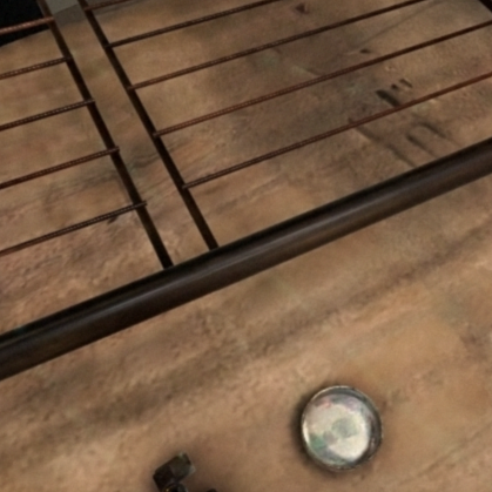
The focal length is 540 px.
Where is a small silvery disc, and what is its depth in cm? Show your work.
Location: (334, 436)
Endpoints: (342, 385), (342, 472)
Size in the image = 472 - 385 = 87 px
Real size ≈ 4.6 cm
Depth = focal length × real size / size in the image = 540 × 4.6 / 87 = 28.6 cm
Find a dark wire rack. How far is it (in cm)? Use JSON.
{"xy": [332, 217], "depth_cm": 20.0}
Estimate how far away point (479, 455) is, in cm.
30.2
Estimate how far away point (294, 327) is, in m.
0.336
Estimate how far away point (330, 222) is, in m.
0.199
